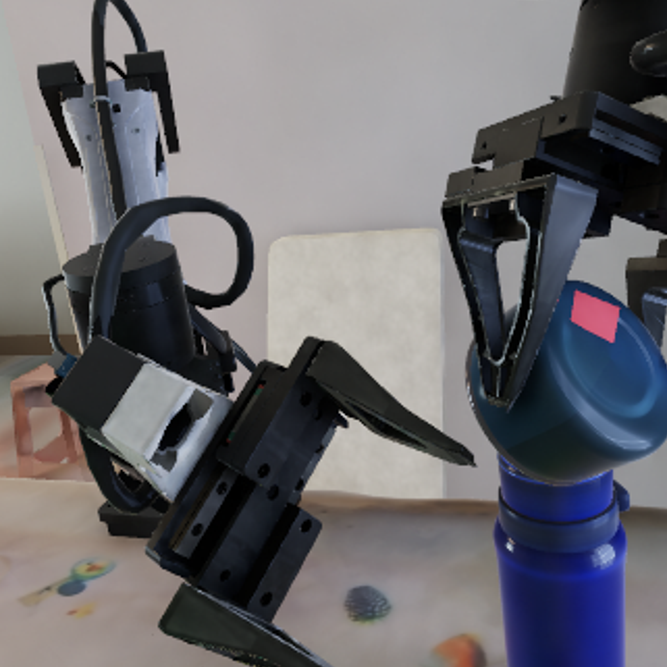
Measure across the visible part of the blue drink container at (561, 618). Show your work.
Physical size ≈ 6.8 cm
Edges: (502, 618), (625, 618)
Size in pixels = 625 - 502 = 123 px
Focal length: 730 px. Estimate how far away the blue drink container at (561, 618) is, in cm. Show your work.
Distance = focal length * physical size / size in pixels = 730 * 6.8 / 123 = 40.4 cm
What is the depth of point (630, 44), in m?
0.257
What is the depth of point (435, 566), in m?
0.625
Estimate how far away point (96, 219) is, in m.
0.484
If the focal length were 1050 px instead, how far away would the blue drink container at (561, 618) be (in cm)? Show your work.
Distance = focal length * physical size / size in pixels = 1050 * 6.8 / 123 = 58.0 cm
